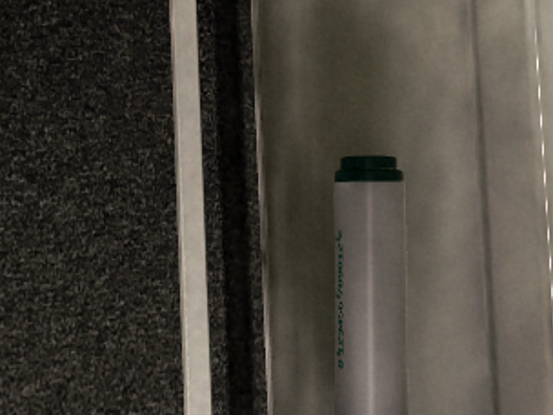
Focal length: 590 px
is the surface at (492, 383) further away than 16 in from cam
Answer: No.
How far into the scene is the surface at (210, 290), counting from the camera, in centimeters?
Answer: 83.0 cm.
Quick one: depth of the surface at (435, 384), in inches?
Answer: 6.9 in.
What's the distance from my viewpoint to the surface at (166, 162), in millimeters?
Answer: 806 mm.
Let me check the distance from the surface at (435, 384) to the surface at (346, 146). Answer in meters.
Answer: 0.076 m.
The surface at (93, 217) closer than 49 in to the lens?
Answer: Yes.
